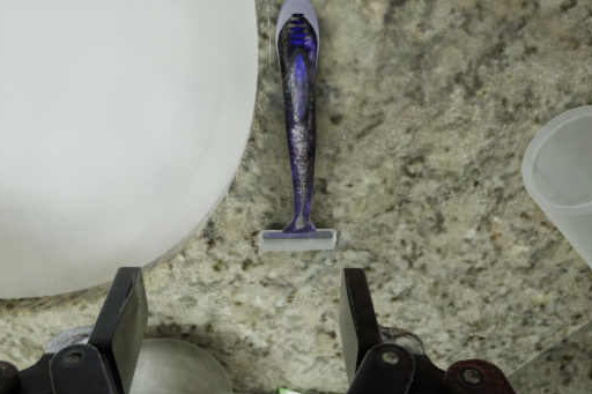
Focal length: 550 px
Q1. Lateral shift needed to align the end effector with the surface at [525, 354]?
A1. 7 inches to the right

Q2. From the jaws, how far left or right is the surface at [30, 153]?
A2. 7 inches to the left

Q3. Robot: what's my move to the purple razor in my own frame, on all axes?
A3. 1 inch to the right, then 3 inches up, then 4 inches forward

Q4. Advance the TCP 10 inches along its approach direction: would it remain short of the surface at [525, 354]? (yes/no)
A4. no

